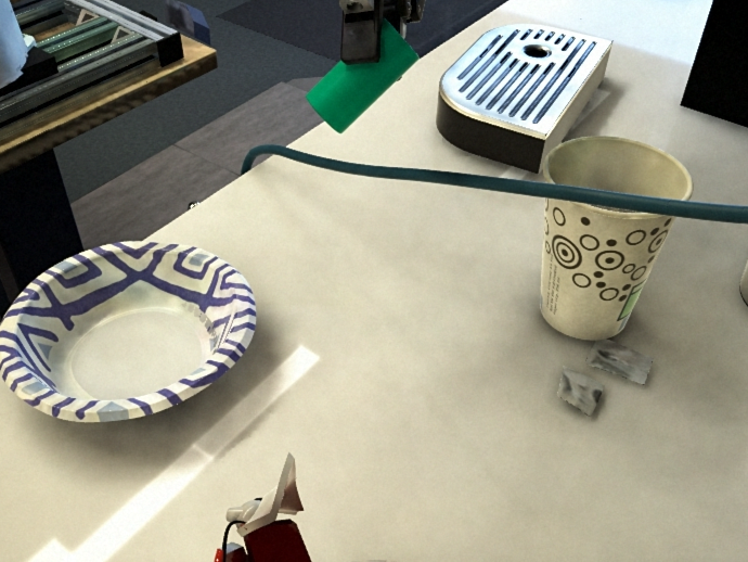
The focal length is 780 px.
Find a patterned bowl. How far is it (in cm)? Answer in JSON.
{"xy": [158, 301], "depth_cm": 54.6}
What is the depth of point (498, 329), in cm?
53.5
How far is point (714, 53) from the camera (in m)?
0.720
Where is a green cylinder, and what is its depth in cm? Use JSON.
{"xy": [366, 81], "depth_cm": 42.6}
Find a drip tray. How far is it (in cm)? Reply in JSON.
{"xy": [537, 98], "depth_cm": 69.3}
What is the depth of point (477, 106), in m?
0.677
